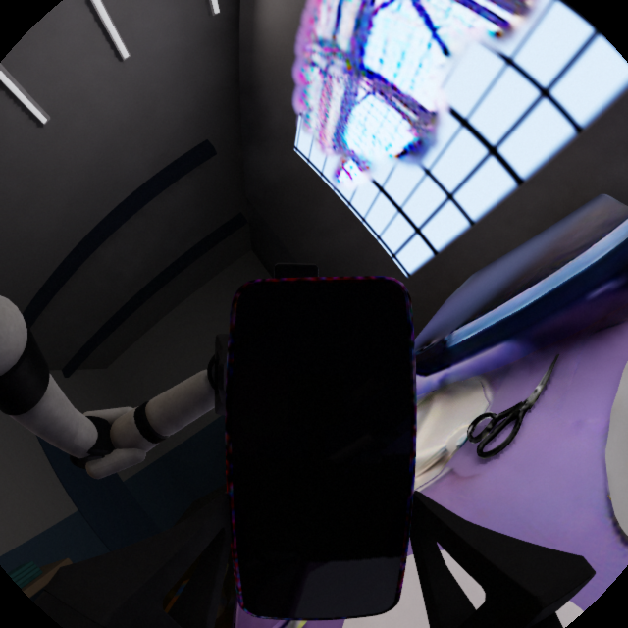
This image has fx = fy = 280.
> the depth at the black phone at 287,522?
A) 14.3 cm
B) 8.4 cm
B
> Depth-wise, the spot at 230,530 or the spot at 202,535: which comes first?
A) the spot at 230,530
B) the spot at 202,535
B
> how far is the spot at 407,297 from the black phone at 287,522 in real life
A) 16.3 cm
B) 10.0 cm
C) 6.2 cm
B
